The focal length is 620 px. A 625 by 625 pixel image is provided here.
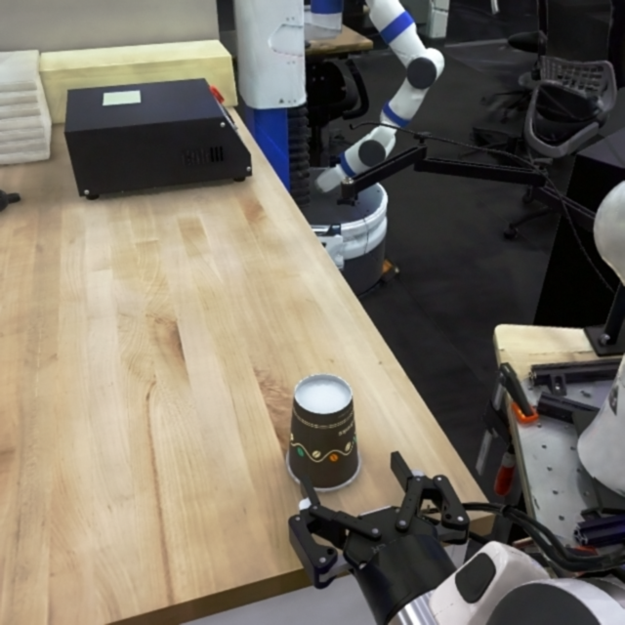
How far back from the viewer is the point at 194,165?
50.17 inches

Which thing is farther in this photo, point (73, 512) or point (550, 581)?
point (73, 512)

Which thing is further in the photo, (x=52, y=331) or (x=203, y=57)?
(x=203, y=57)

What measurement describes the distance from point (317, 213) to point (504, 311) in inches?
32.43

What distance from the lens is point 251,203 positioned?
1.249 m

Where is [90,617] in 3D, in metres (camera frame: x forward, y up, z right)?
(0.568, -0.278, -0.203)

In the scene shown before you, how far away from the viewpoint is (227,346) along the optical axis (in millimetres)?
884

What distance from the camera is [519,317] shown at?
240.2 centimetres

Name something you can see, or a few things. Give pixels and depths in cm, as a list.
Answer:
- brown cup (334, 454): 65.6 cm
- dark box (156, 134): 121.7 cm

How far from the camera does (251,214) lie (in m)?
1.211

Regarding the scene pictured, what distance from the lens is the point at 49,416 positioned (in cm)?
77.4

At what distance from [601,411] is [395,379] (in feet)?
0.886

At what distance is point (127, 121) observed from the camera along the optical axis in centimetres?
121.2

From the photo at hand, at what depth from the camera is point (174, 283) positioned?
1.015 m

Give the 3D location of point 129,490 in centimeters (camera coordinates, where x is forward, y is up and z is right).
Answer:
(68.2, -19.5, -20.0)

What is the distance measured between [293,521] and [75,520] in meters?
0.264

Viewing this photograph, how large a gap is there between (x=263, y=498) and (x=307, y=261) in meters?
0.492

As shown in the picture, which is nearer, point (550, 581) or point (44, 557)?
point (550, 581)
